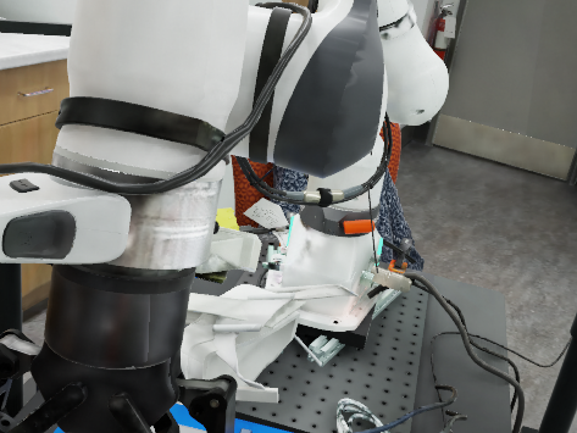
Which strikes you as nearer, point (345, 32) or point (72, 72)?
point (72, 72)

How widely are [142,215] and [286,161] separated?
0.122m

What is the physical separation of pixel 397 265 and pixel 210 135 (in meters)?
0.902

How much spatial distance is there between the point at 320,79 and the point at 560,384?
58.4cm

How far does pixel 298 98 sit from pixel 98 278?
0.490ft

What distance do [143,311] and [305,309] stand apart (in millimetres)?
620

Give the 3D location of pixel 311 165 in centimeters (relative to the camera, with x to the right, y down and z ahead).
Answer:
(1.4, -3.1, 41.3)

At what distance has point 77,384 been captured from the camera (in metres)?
0.368

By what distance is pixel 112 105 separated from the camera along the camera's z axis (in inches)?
12.33

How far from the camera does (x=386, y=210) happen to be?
1.637m

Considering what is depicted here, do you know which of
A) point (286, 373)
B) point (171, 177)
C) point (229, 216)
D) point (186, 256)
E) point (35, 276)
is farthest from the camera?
point (35, 276)

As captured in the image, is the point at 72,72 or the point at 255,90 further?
the point at 255,90

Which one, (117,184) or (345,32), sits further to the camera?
(345,32)

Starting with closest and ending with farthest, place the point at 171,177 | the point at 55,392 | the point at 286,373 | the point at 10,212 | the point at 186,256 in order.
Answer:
the point at 10,212, the point at 171,177, the point at 186,256, the point at 55,392, the point at 286,373

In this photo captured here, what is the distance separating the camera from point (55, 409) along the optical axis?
37.1 centimetres

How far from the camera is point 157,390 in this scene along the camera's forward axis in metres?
0.369

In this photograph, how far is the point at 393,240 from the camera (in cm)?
171.9

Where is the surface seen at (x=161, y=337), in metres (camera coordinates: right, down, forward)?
(-0.066, 0.063, 0.355)

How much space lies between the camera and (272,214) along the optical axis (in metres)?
1.199

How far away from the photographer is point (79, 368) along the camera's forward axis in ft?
1.223

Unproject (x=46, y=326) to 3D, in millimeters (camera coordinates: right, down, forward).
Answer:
(-126, 57, 359)

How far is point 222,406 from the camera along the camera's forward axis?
363mm

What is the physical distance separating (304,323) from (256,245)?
0.513 m
